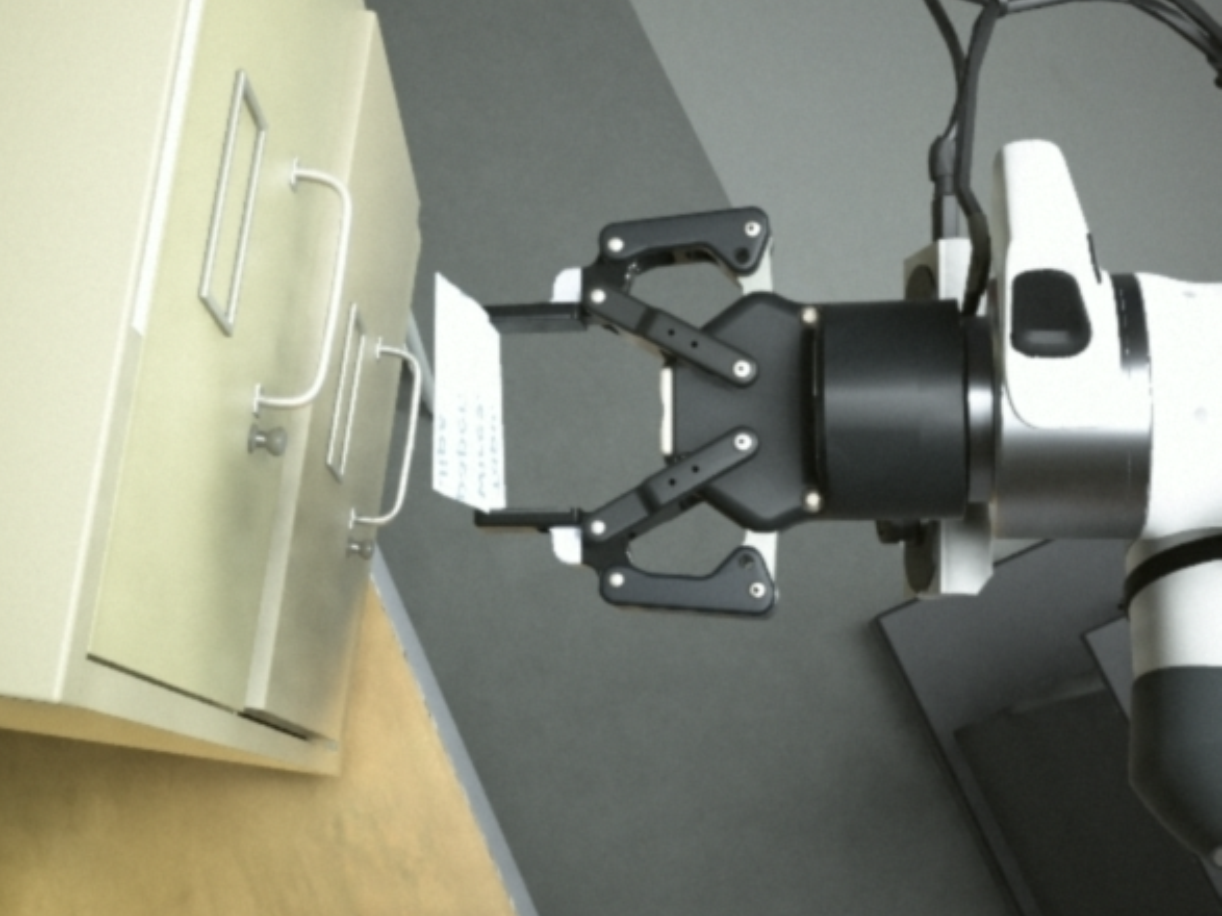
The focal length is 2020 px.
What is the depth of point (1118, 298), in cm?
64.5
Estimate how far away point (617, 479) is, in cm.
228.3
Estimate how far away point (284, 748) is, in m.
1.06
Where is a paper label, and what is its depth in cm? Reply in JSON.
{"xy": [479, 438], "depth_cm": 69.6}
